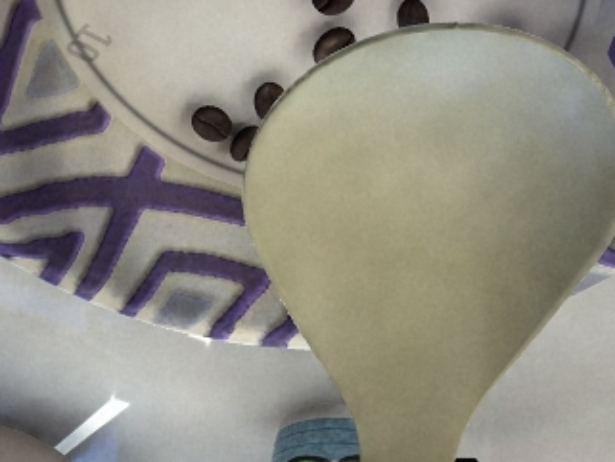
Input: How far does the beige utensil at (508, 137) lie from the point of view of this shot?
Output: 6.9cm
Input: Between the beige utensil at (508, 137) and pixel (113, 4), what's the distance?
Output: 10.1cm
Input: How far into the scene is pixel (614, 165), counting from the camera?
Output: 6.6cm
